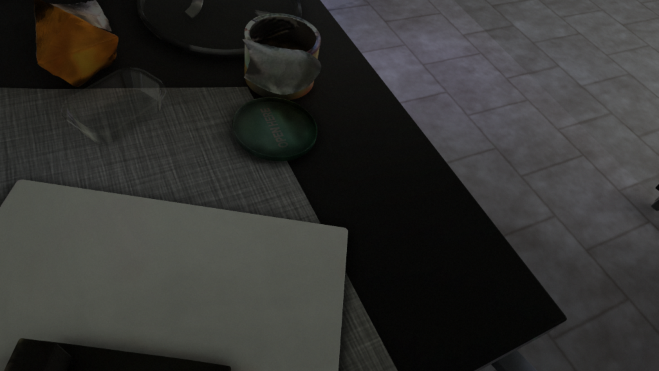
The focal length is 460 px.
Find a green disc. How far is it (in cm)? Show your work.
Position in the image: (270, 136)
Opposite edges: (232, 129), (317, 129)
Span in pixels = 317 − 232 = 85 px
True span ≈ 9.1 cm
Distance from the camera = focal length × true span ÷ span in pixels = 460 × 9.1 ÷ 85 = 49.2 cm
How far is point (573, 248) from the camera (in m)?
1.391
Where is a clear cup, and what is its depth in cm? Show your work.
Position in the image: (109, 121)
Opposite edges: (78, 128), (155, 77)
Span in pixels = √((155 − 78)² + (128 − 77)²) = 92 px
True span ≈ 9.6 cm
Distance from the camera = focal length × true span ÷ span in pixels = 460 × 9.6 ÷ 92 = 48.0 cm
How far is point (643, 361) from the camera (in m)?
1.200
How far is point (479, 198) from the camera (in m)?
1.459
